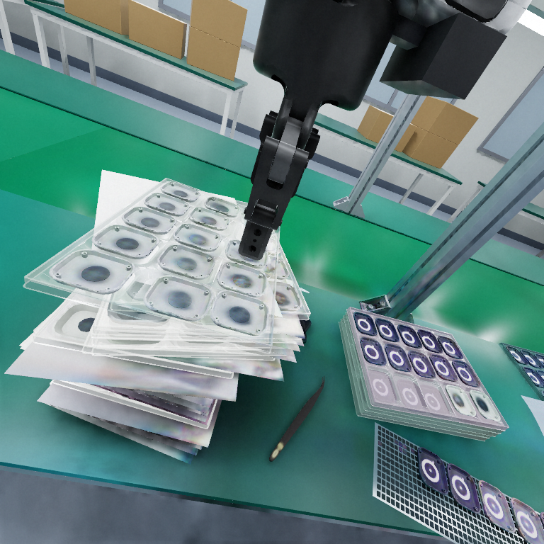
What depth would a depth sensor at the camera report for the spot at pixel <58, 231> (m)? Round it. 0.41 meters
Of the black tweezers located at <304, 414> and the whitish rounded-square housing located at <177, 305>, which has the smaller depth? The whitish rounded-square housing
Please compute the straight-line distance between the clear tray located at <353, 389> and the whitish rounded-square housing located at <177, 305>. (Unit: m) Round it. 0.31 meters
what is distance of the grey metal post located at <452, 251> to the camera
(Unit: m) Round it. 0.40 meters
